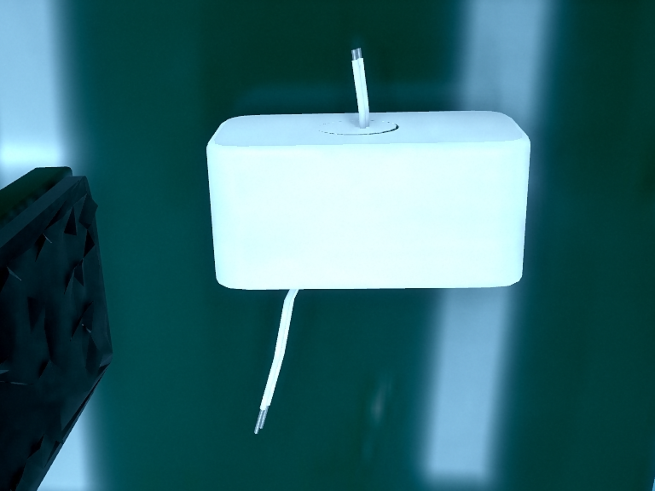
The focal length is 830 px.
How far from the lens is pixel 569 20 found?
11.0 centimetres

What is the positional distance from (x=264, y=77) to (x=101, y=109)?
24 millimetres

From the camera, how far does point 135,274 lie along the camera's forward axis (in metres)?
0.124

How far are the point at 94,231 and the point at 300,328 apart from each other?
45mm

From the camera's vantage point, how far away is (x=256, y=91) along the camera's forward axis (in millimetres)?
114

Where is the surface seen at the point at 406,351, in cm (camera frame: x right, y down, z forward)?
(1.2, 1.6, 12.7)

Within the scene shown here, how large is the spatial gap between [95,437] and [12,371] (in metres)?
0.072

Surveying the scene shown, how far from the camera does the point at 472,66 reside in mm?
112

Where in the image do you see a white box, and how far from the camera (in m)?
[447, 196], 0.096 m

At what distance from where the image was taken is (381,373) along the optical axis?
0.129m

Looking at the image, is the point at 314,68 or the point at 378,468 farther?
the point at 378,468

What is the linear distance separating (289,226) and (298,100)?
2.4cm

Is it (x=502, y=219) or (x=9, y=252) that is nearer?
(x=9, y=252)

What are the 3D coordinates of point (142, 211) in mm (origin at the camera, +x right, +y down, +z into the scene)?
(-27, -5, 121)

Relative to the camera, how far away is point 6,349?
66 mm

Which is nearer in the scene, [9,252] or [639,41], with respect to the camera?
[9,252]

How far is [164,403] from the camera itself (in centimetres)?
13.2

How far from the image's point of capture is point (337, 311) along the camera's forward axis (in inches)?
4.93
